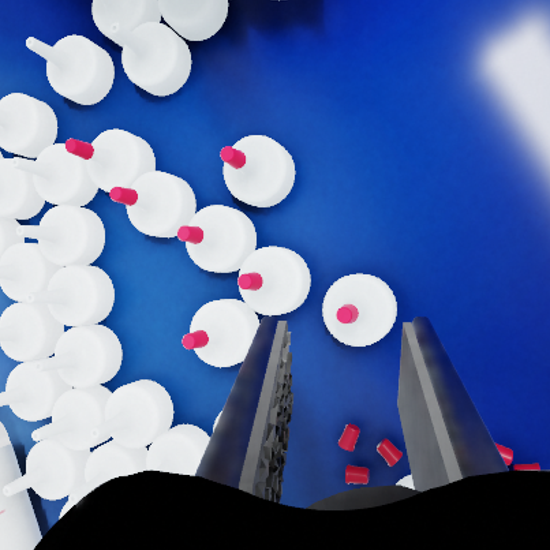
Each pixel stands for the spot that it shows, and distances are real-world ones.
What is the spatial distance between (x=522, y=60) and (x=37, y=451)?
1.027 ft

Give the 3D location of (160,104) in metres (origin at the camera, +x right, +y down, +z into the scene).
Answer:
(-0.060, -0.092, 0.253)

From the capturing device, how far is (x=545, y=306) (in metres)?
0.181

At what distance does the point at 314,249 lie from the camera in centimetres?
22.1

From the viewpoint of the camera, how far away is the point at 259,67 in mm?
232

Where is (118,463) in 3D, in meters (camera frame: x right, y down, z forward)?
(-0.079, 0.097, 0.244)

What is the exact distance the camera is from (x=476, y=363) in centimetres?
19.2

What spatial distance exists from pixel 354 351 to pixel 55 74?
21.6 cm

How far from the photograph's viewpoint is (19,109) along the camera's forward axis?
0.268 metres

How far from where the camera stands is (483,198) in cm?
19.1

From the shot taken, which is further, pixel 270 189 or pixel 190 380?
pixel 190 380

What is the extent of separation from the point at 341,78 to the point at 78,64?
0.460ft

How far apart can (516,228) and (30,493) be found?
30.5 cm

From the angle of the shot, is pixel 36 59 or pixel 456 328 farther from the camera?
pixel 36 59

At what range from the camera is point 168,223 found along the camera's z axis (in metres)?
0.234

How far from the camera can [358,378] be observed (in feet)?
0.696

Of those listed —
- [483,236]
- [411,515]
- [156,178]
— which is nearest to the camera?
[411,515]
